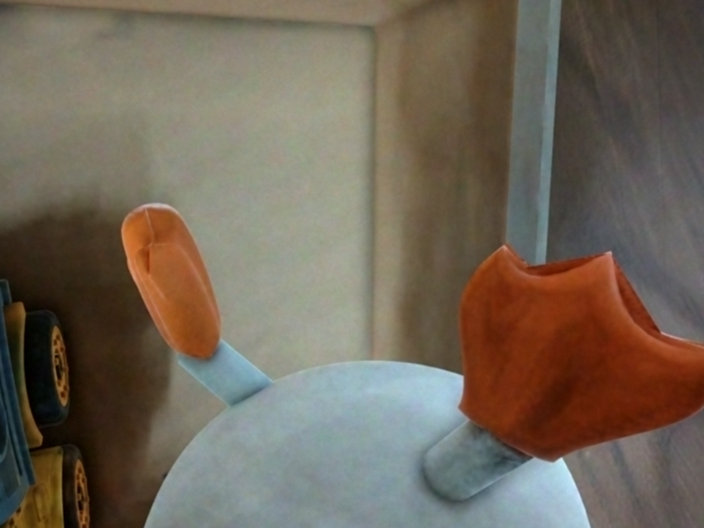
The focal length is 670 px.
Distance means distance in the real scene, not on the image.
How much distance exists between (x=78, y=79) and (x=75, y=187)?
0.102 ft

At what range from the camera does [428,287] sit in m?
0.18

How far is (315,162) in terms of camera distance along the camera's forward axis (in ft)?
0.71

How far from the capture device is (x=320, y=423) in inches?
2.53

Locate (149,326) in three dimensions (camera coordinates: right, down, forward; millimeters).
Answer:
(-64, 20, 212)

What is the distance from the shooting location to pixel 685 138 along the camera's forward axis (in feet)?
0.85

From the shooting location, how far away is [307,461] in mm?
61

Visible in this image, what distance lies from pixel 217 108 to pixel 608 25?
144 millimetres

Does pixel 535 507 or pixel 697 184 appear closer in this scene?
pixel 535 507

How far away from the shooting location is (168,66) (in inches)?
7.84

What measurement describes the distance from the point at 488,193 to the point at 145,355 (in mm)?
123

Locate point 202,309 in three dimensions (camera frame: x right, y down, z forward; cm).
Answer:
(-1.7, 0.5, 7.5)

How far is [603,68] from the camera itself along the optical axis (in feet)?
0.80

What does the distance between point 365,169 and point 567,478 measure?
0.16 meters

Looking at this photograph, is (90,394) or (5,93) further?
(90,394)

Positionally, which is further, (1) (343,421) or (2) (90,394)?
(2) (90,394)

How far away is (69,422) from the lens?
0.21 meters
